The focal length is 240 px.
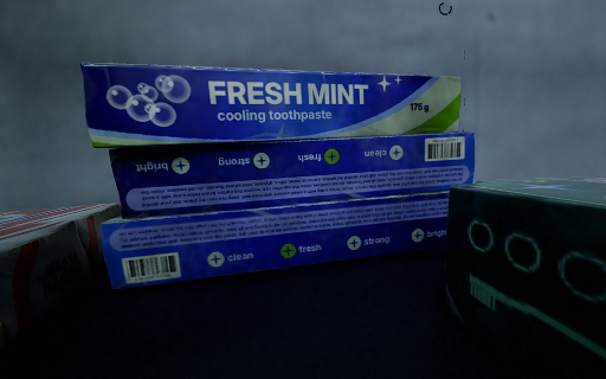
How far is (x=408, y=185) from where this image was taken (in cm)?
14.3

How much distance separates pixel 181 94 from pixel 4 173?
0.191 metres

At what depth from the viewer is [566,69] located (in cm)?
24.2

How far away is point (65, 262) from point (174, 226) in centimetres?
5.1

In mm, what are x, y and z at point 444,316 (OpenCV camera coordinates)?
(52, 47, 89)

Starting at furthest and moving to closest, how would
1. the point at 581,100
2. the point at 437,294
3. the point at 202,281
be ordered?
the point at 581,100
the point at 202,281
the point at 437,294

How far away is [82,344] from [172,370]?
4.1cm

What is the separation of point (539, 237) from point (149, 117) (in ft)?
0.465

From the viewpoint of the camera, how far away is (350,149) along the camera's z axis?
0.134 meters

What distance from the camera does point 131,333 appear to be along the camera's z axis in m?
0.090

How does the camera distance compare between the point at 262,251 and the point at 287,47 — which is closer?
the point at 262,251

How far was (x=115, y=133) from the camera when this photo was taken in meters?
0.105

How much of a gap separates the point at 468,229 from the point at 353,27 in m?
0.202

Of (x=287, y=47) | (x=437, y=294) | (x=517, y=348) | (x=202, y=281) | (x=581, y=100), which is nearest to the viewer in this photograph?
(x=517, y=348)

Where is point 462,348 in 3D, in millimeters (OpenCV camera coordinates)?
(49, 49, 75)

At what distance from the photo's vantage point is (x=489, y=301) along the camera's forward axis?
7.2 cm

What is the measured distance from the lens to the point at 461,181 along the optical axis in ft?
0.485

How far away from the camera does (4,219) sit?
0.144 m

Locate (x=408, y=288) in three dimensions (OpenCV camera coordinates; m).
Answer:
(0.048, 0.045, 0.109)

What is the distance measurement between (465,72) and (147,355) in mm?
302

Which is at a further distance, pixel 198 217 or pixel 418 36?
pixel 418 36

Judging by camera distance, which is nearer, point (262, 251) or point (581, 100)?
point (262, 251)

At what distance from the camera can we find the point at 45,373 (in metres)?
0.074
